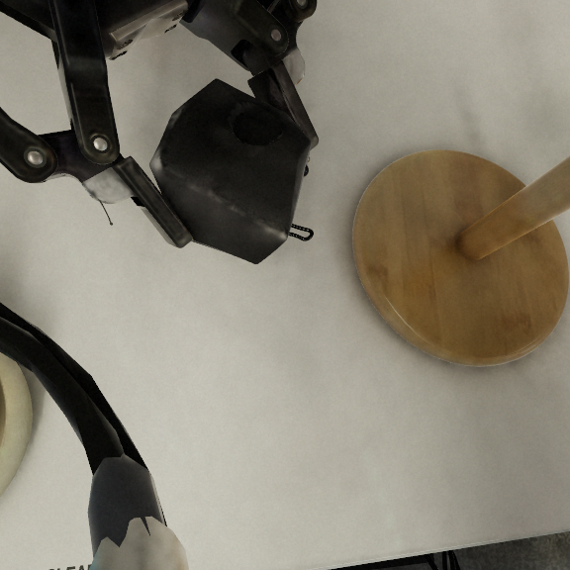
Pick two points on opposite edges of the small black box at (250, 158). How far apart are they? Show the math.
Actual size ≈ 6.4 cm
Edges: (206, 246), (276, 107)
Size in the image = sqrt((276 - 206)^2 + (246 - 107)^2) = 156 px
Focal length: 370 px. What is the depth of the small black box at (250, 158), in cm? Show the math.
Depth = focal length * actual size / size in the image = 370 * 6.4 / 156 = 15.2 cm
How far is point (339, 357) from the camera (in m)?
0.239
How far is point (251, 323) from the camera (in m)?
0.236
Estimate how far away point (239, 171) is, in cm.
14.0
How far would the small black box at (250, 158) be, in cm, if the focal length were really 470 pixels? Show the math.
Depth = focal length * actual size / size in the image = 470 * 6.4 / 156 = 19.3 cm
